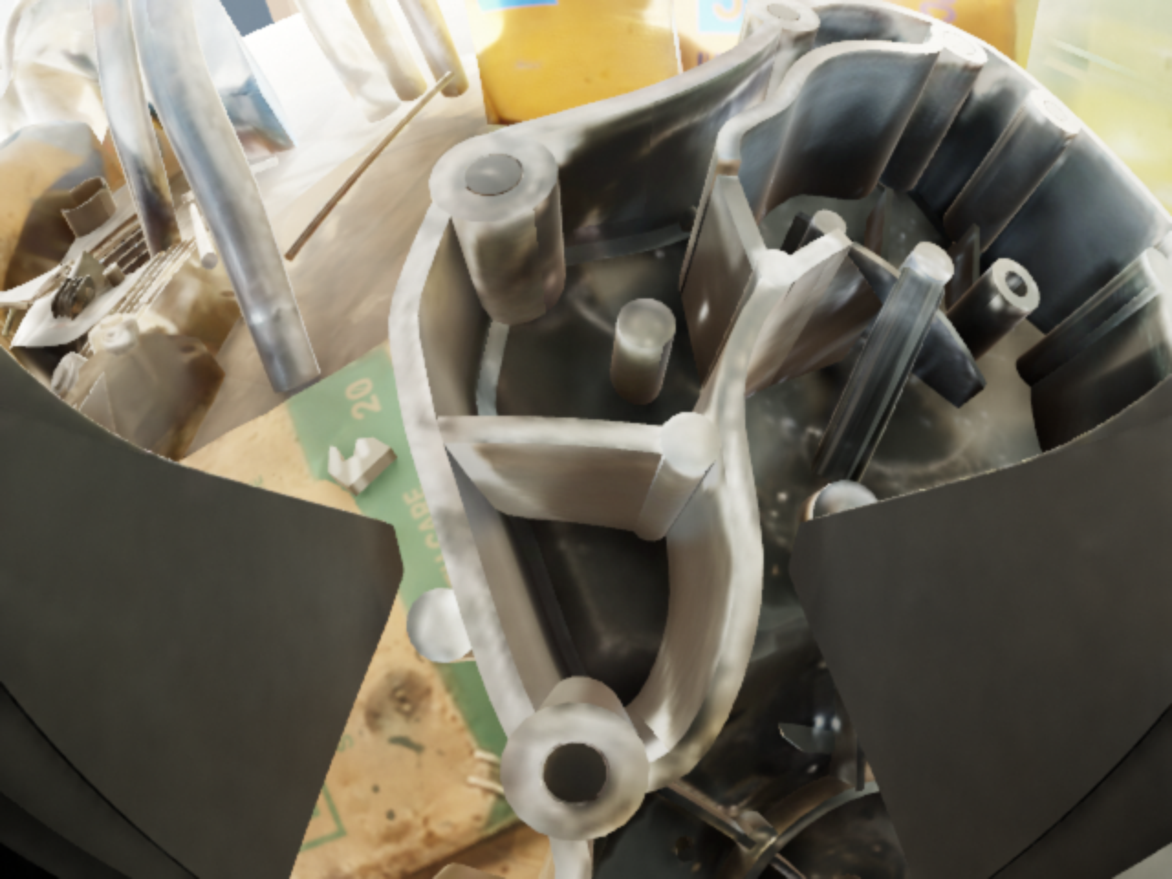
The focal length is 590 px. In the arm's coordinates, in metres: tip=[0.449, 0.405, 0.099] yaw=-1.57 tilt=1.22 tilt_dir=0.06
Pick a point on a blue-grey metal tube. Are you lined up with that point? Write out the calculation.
Blue-grey metal tube: at (202, 143)
Spot straight below the gripper: (623, 633)
Error right in the picture ≈ -0.247 m
Error up in the picture ≈ 0.283 m
Picture right, in the arm's axes = (cos(yaw), sin(yaw)) = (cos(-1.57), sin(-1.57)) = (0.001, -1.000)
Picture up, in the arm's axes = (-sin(yaw), cos(yaw)) = (1.000, 0.001)
Move = error right × picture right + error up × picture up = -0.247 × (0.001, -1.000) + 0.283 × (1.000, 0.001) = (0.283, 0.247) m
Goal = tip + move = (0.449, 0.405) + (0.283, 0.247) = (0.732, 0.652) m
Length of the move = √(0.283² + 0.247²) = 0.376 m
Lined up (within 0.02 m)? 0.376 ≥ 0.02, so no
